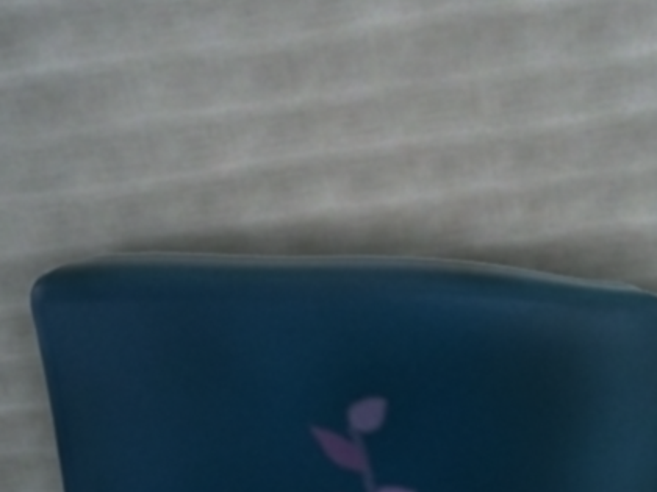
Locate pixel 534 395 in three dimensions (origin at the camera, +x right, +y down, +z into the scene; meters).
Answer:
(0.025, 0.018, 0.066)

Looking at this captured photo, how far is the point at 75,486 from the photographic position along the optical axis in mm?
78

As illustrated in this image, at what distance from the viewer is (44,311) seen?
2.99 inches

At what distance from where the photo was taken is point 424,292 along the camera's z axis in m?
0.068

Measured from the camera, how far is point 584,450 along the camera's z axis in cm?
6.6

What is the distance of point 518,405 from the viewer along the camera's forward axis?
0.067 metres

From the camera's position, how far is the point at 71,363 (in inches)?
3.00

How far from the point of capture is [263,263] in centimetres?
7.7

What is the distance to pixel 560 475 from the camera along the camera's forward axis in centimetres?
6.7

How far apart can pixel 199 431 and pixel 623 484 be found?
0.055 m

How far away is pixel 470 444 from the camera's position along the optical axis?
0.068 meters

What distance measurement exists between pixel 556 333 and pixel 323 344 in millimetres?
29

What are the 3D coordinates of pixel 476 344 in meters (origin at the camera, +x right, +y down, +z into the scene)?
(0.018, 0.012, 0.067)

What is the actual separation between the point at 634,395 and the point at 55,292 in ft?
0.237

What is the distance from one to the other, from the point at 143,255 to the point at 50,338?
0.015 meters

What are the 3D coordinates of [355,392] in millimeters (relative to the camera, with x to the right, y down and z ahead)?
(3, 18, 70)

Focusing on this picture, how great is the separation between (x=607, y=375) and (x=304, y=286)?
39 mm
